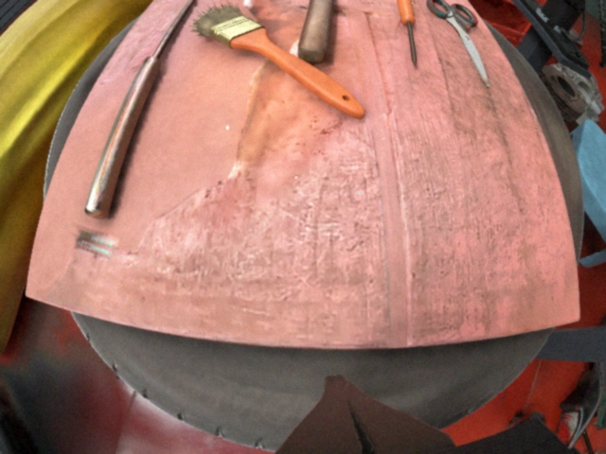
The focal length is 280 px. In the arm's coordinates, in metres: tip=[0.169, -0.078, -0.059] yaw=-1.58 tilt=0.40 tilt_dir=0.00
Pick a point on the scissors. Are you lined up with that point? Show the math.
Scissors: at (453, 19)
Where the gripper would land: (328, 371)
Error right in the image ≈ 0.155 m
Error up in the image ≈ 0.329 m
Image right, in the arm's axes = (cos(yaw), sin(yaw)) = (cos(-1.58), sin(-1.58)) = (-0.009, -1.000)
Image up, in the arm's axes = (-sin(yaw), cos(yaw)) = (1.000, -0.009)
Move = error right · image right + error up · image up = 0.155 · (-0.009, -1.000) + 0.329 · (1.000, -0.009) = (0.328, -0.158) m
New position = tip + move = (0.169, -0.078) + (0.328, -0.158) = (0.497, -0.236) m
Length of the move = √(0.328² + (-0.158)²) = 0.364 m
Lined up (within 0.02 m)? 0.364 ≥ 0.02, so no
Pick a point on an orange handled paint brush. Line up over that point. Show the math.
Orange handled paint brush: at (257, 40)
Where the gripper would land: (328, 371)
Error right in the image ≈ -0.052 m
Error up in the image ≈ 0.236 m
Image right, in the arm's axes = (cos(yaw), sin(yaw)) = (cos(-1.58), sin(-1.58)) = (-0.009, -1.000)
Image up, in the arm's axes = (-sin(yaw), cos(yaw)) = (1.000, -0.009)
Move = error right · image right + error up · image up = -0.052 · (-0.009, -1.000) + 0.236 · (1.000, -0.009) = (0.236, 0.050) m
New position = tip + move = (0.169, -0.078) + (0.236, 0.050) = (0.405, -0.028) m
Length of the move = √(0.236² + 0.050²) = 0.241 m
Lined up to begin with (within 0.02 m)? 0.241 ≥ 0.02, so no
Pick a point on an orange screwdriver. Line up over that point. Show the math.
Orange screwdriver: at (401, 6)
Where the gripper would land: (328, 371)
Error right in the image ≈ 0.087 m
Error up in the image ≈ 0.321 m
Image right, in the arm's axes = (cos(yaw), sin(yaw)) = (cos(-1.58), sin(-1.58)) = (-0.009, -1.000)
Image up, in the arm's axes = (-sin(yaw), cos(yaw)) = (1.000, -0.009)
Move = error right · image right + error up · image up = 0.087 · (-0.009, -1.000) + 0.321 · (1.000, -0.009) = (0.320, -0.090) m
New position = tip + move = (0.169, -0.078) + (0.320, -0.090) = (0.489, -0.168) m
Length of the move = √(0.320² + (-0.090)²) = 0.332 m
Lined up to begin with (within 0.02 m)? 0.332 ≥ 0.02, so no
